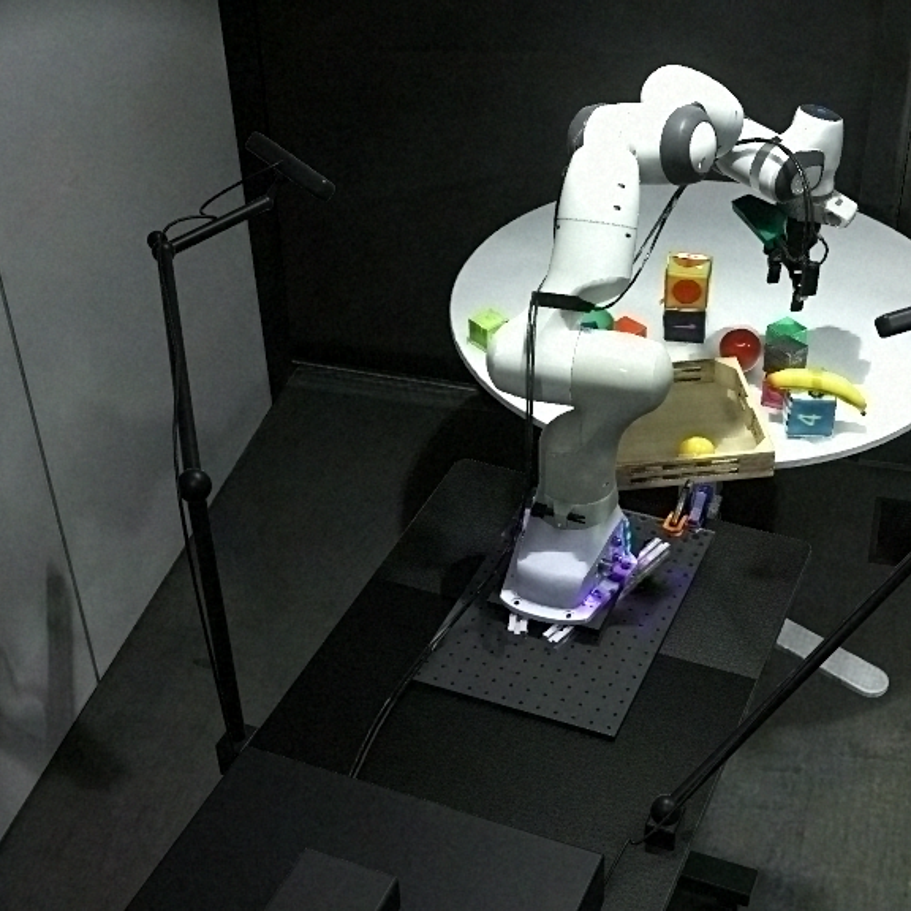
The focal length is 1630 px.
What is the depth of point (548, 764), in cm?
213.6
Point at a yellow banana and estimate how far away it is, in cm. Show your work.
Pixel: (843, 389)
Edges: (777, 371), (864, 399)
Apparent size = √((864 − 777)² + (399 − 371)²) = 91 px
Real size ≈ 15.7 cm
Depth = focal length × real size ÷ apparent size = 1630 × 15.7 ÷ 91 = 281.2 cm
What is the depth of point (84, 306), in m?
3.015
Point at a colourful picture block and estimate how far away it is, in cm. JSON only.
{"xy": [695, 282], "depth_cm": 293.8}
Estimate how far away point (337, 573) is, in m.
3.589
